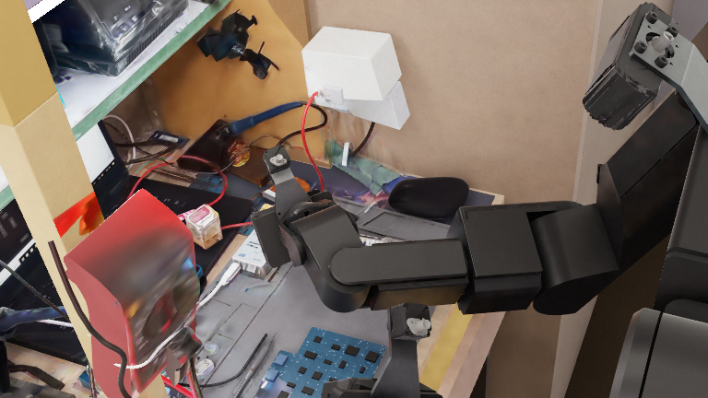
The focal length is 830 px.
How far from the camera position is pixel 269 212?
101.6 centimetres

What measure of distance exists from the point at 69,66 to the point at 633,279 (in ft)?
5.04

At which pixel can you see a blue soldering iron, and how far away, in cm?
(241,123), 124.9 cm

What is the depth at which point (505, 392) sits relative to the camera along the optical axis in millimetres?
1597

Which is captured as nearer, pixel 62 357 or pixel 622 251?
pixel 622 251

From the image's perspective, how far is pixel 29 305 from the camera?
3.643 ft

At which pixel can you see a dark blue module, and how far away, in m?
(171,137), 1.390 m

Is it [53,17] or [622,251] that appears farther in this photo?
[53,17]

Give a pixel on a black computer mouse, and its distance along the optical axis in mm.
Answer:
(408, 197), 1195 mm

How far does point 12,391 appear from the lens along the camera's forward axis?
100.8cm

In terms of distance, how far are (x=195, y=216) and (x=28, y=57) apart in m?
0.62

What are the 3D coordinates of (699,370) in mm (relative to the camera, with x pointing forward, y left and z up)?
(379, -158, -78)

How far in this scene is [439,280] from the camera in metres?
0.90

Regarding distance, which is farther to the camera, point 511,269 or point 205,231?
point 205,231

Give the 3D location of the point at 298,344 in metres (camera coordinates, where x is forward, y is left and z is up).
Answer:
(1.042, 0.070, -0.182)

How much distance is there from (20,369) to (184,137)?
487 millimetres

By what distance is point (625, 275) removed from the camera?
2.09m

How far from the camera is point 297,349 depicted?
103.5cm

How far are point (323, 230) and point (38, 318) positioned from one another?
33.7 centimetres

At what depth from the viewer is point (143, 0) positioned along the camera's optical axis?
3.351ft

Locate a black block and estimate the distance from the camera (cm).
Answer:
(202, 155), 129.8 cm
